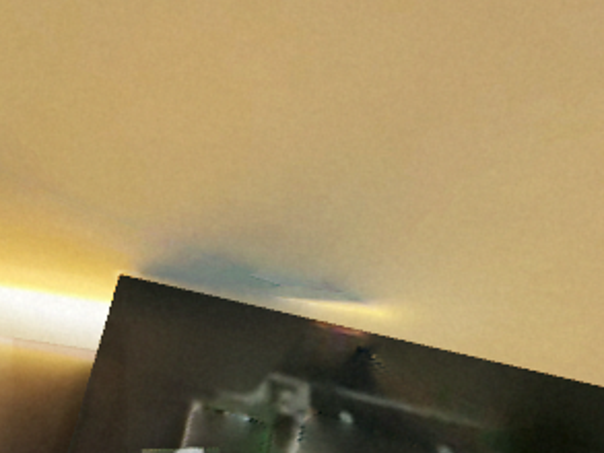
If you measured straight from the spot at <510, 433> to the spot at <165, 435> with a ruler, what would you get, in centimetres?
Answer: 12.5 cm.
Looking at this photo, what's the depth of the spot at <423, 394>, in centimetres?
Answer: 20.6 cm.
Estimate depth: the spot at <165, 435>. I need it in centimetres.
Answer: 18.5 cm.
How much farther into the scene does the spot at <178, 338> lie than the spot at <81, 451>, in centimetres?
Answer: 2.7 cm.
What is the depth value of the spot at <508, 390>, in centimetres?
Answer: 21.2 cm.
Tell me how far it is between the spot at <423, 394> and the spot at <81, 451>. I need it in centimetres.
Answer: 12.8 cm.
